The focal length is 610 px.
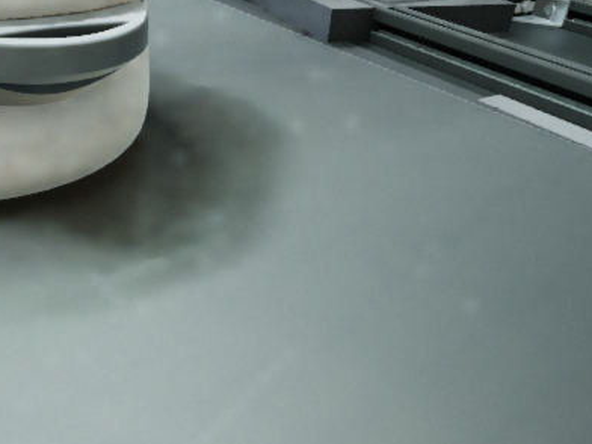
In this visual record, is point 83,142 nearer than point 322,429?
No

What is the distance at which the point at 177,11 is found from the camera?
0.358 m

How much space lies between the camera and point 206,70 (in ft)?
0.895

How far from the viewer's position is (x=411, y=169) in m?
0.208

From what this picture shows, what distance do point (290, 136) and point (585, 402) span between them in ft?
0.429

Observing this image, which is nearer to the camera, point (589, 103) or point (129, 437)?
point (129, 437)

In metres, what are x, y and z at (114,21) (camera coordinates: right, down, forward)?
(-0.042, -0.047, 0.139)

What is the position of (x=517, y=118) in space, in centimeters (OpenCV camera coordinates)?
(9.5, -4.5, 26.5)

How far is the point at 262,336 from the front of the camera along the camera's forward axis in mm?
130

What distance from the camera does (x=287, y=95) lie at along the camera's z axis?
256 mm

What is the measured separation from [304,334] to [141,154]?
0.307ft

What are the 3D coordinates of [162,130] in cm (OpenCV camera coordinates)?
(-4.7, -3.2, 21.3)

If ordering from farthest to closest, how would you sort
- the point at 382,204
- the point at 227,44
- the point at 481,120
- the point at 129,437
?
the point at 227,44
the point at 481,120
the point at 382,204
the point at 129,437

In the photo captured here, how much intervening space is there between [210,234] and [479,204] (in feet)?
0.282

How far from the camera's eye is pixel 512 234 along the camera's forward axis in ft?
0.586

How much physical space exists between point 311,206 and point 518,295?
6.1 centimetres

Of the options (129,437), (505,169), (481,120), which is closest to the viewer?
(129,437)

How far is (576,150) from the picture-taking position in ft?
0.785

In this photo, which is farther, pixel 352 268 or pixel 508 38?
pixel 508 38

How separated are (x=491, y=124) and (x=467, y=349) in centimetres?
14.3

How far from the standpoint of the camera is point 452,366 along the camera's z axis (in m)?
0.130

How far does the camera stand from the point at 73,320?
0.127m

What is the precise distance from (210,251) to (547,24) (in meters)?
0.369
